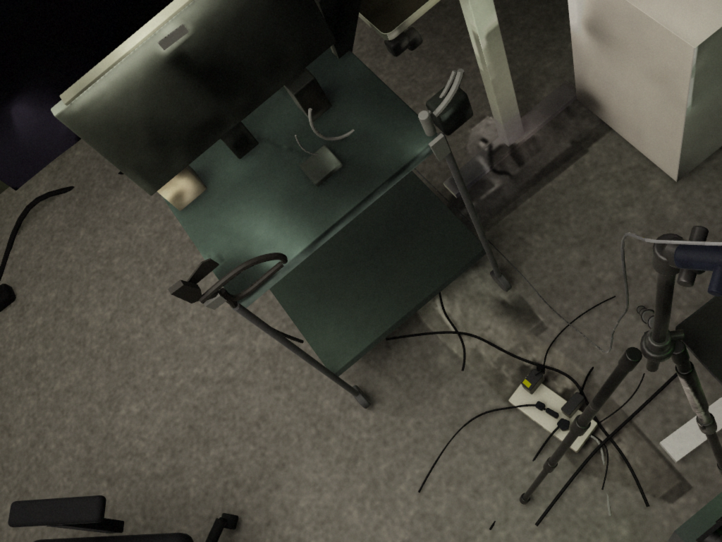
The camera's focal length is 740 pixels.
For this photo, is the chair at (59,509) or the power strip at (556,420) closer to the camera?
chair

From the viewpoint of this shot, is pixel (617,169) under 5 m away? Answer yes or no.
Yes.

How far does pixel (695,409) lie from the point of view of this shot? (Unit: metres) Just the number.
1.33

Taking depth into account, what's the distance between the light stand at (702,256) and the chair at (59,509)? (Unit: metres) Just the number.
1.52

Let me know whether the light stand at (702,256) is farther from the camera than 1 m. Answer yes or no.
No.

